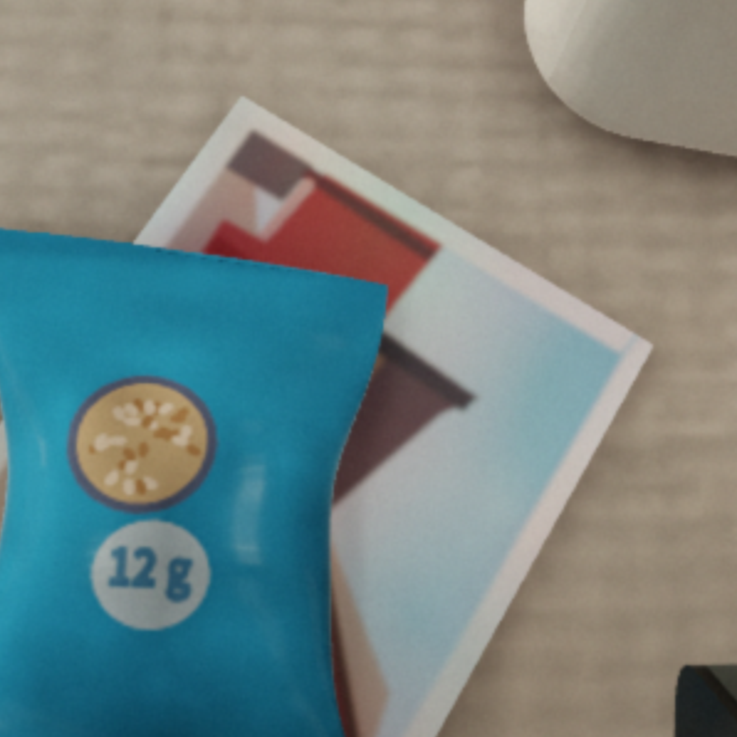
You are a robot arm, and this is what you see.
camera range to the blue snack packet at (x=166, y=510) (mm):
220
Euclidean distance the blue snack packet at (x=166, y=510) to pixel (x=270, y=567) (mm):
19
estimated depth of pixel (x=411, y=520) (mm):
253
